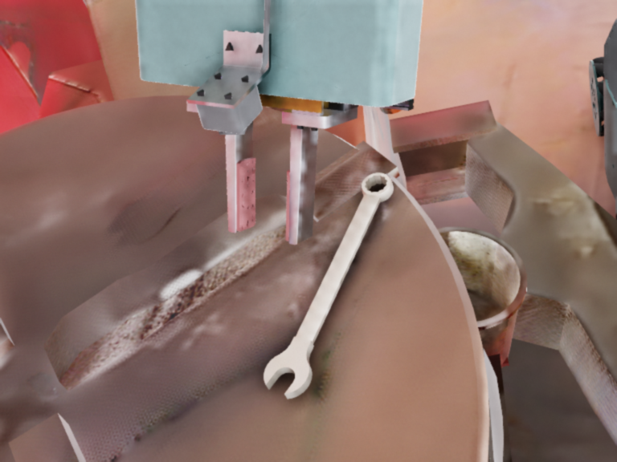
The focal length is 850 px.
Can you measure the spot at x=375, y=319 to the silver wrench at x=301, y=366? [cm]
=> 5.1 centimeters
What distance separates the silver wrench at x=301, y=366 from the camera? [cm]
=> 47.3 centimeters
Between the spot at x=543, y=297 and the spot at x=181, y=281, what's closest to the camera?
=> the spot at x=181, y=281
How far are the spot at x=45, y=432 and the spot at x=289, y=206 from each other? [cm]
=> 18.9 centimeters
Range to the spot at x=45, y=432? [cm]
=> 47.9 centimeters
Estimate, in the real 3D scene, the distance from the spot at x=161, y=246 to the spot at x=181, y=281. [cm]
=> 5.9 centimeters
